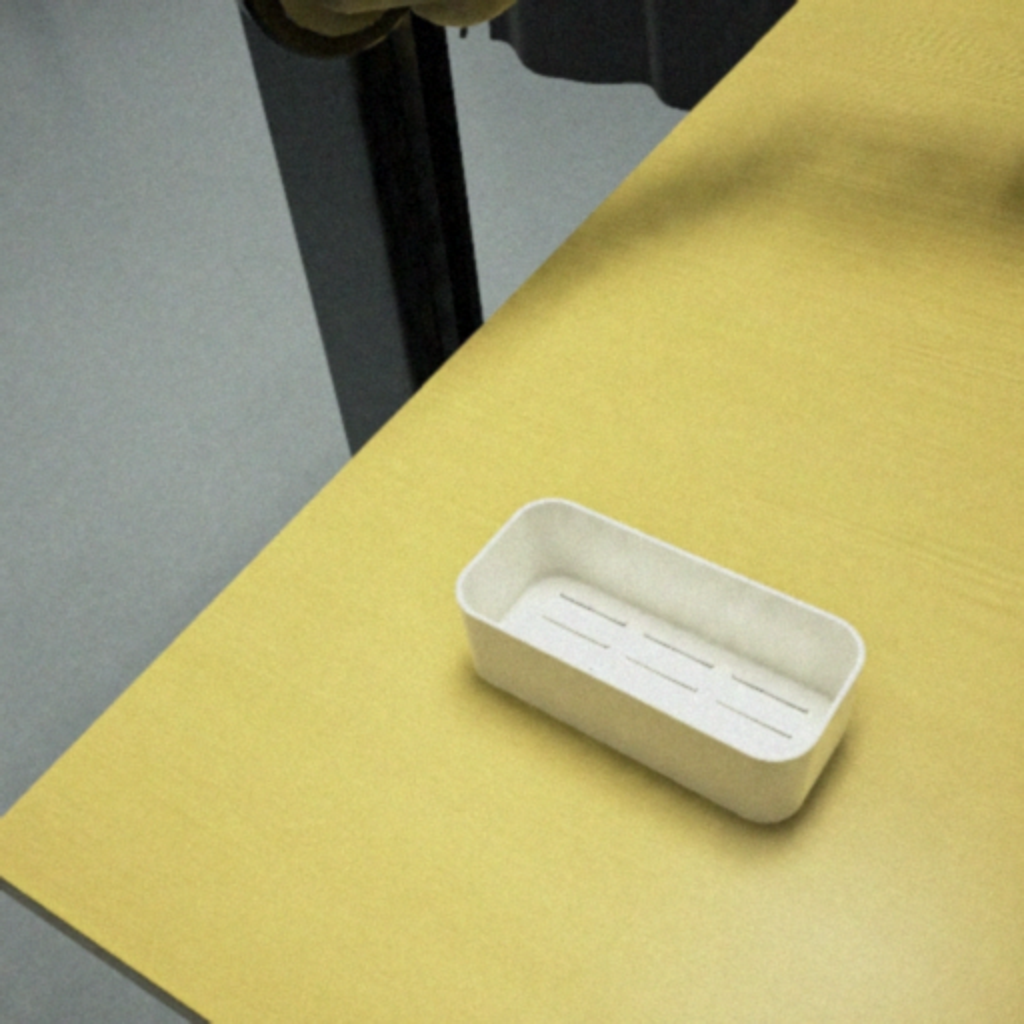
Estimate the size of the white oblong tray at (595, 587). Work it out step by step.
Actual size ≈ 16.1 cm
Edge pixels: (479, 552), (837, 742)
Size in the image = √((837 - 479)² + (742 - 552)²) = 405 px
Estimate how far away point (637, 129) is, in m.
2.19
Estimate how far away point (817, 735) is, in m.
0.43
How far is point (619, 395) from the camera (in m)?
0.64
